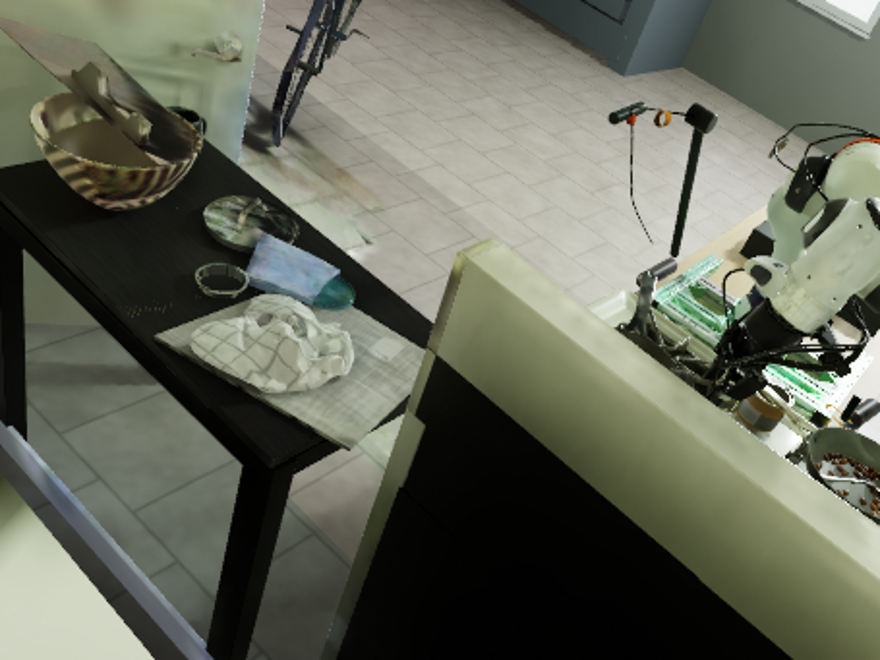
**Question:** So how far away from us is the checkered cloth at (308, 362) in this picture (meters)?
**Answer:** 1.48

**Question:** Edge to edge, how wide is the checkered cloth at (308, 362) (meters)?
**Answer:** 0.21

